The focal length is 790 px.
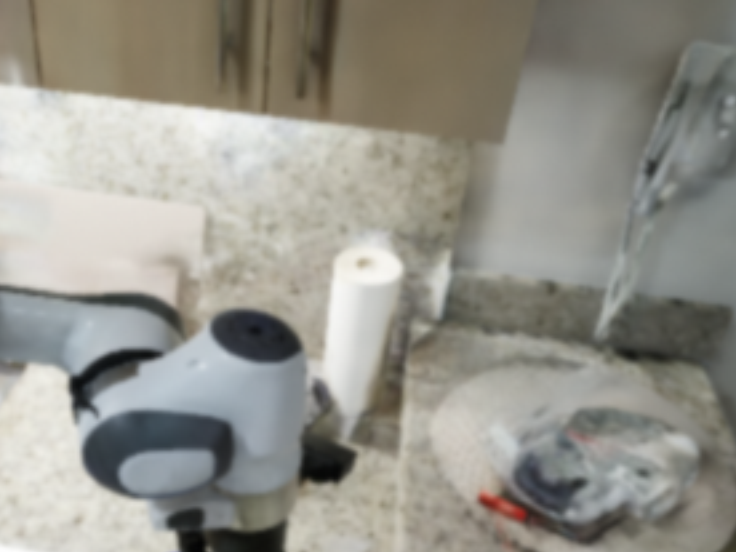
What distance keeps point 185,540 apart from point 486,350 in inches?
30.24

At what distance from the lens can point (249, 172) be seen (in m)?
1.319

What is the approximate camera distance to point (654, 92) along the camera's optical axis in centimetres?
121.8

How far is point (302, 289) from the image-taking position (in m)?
1.441

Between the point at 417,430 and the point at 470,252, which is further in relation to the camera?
the point at 470,252

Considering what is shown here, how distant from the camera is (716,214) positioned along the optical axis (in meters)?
1.316

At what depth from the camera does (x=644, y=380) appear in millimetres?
1377

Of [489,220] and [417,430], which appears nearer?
[417,430]

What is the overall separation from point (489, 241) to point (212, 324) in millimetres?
868

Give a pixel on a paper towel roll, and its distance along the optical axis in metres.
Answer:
(364, 305), 1.240 metres

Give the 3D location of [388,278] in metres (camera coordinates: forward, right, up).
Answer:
(1.234, 0.028, -0.004)

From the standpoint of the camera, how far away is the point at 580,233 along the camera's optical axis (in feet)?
4.441

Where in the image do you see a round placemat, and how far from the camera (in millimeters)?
(468, 444), 1190 millimeters

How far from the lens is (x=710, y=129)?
1197mm

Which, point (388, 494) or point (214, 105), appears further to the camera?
point (388, 494)

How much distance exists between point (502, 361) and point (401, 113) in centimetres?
58.5

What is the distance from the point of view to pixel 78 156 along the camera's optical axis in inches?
52.34

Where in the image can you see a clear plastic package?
[628,457]

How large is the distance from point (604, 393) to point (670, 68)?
50.5 cm

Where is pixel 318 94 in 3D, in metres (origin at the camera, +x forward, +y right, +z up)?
(0.912, -0.059, 0.210)
